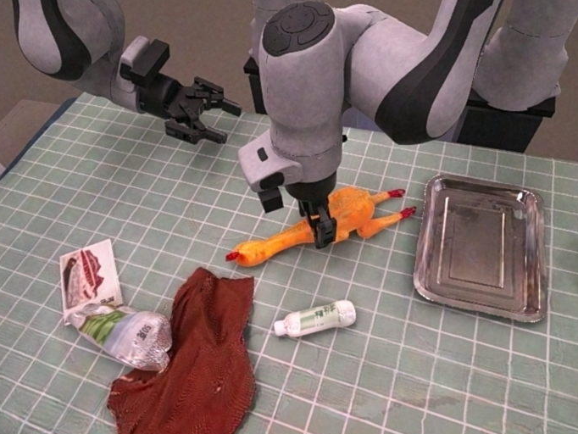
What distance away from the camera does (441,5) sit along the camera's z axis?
358mm

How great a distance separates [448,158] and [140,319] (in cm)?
61.0

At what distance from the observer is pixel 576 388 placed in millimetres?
491

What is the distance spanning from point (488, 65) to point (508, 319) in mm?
506

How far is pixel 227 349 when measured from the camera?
54.5cm

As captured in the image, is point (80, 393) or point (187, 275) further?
point (187, 275)

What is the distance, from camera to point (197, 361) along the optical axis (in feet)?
1.779

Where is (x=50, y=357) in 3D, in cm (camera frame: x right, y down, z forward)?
(-36.8, 21.8, 58.4)

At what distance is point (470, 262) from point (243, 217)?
1.281 ft

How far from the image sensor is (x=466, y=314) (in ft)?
1.855

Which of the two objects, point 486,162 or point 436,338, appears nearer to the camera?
point 436,338

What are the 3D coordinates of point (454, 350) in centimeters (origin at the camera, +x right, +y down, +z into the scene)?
(23.4, 19.0, 53.4)

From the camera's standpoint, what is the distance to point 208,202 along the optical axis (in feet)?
2.429

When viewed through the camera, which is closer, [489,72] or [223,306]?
[223,306]

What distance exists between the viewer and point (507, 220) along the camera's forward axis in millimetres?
653

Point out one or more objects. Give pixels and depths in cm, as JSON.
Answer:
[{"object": "crumpled plastic bag", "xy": [130, 331], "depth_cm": 53.5}, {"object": "reddish-brown cloth", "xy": [205, 348], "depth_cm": 55.1}, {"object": "tray", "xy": [491, 260], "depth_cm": 61.3}, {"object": "orange rubber chicken", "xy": [360, 209], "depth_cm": 62.3}, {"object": "white bottle", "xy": [302, 319], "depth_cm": 54.6}]

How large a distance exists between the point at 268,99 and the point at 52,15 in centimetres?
36.0

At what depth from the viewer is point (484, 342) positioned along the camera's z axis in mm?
538
